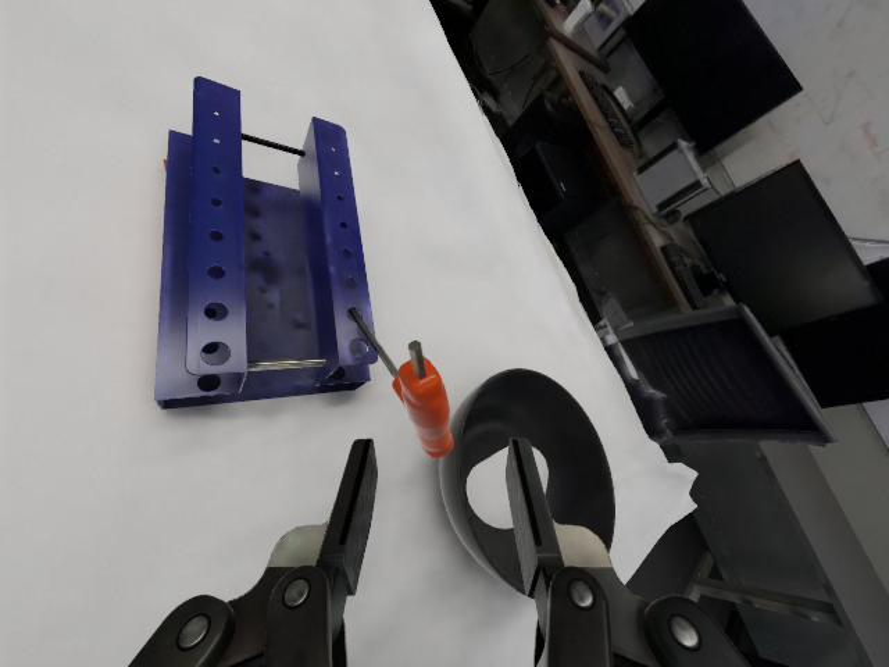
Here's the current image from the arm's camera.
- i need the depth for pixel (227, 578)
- 0.190 meters
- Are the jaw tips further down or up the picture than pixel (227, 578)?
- up
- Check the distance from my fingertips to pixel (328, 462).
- 0.158 meters
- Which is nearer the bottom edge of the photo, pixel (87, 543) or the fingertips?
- pixel (87, 543)
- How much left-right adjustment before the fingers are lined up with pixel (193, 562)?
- 0.140 meters to the left
